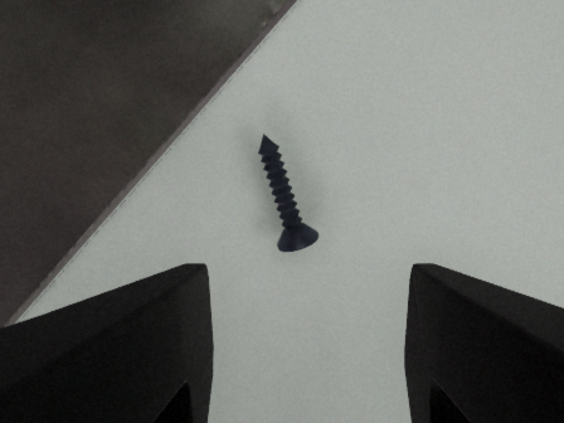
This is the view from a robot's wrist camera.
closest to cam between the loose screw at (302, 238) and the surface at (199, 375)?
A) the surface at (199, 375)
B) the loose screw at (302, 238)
A
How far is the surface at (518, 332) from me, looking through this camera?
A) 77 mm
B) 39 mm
B
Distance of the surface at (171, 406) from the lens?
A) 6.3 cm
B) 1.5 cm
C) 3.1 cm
A
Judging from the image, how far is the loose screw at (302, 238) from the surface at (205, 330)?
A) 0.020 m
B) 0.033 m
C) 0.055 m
B
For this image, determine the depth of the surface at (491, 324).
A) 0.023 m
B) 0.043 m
B
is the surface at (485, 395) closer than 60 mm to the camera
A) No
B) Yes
B
